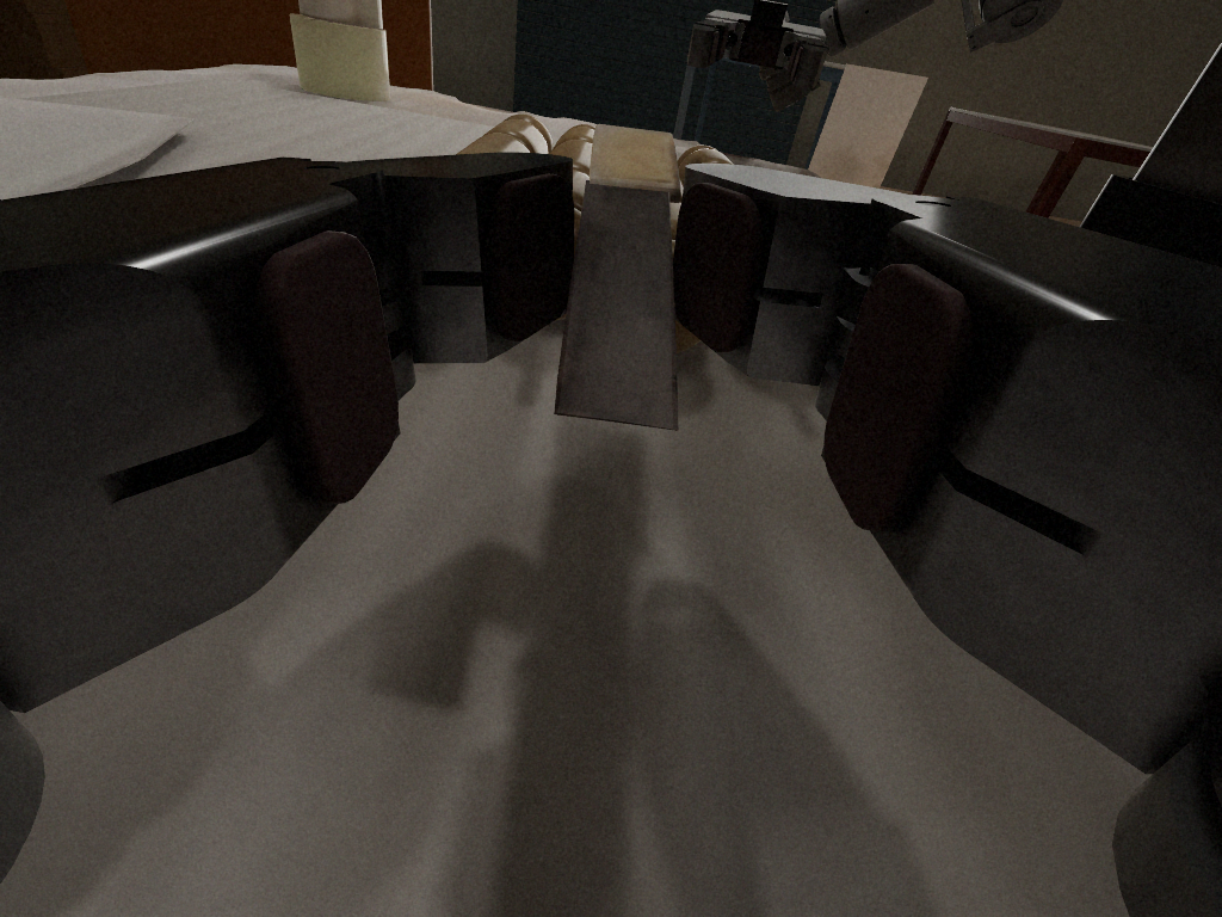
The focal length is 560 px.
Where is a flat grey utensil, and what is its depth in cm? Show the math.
Position in the image: (616, 241)
Edge pixels: (572, 269), (674, 281)
Size in pixels = sqrt((674 - 572)**2 + (281 - 269)**2) = 103 px
Actual size ~ 2.2 cm
Depth = focal length * actual size / size in pixels = 560 * 2.2 / 103 = 12.0 cm
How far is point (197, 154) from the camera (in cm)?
38.2
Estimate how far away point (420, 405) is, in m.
0.19
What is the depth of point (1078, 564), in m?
0.05
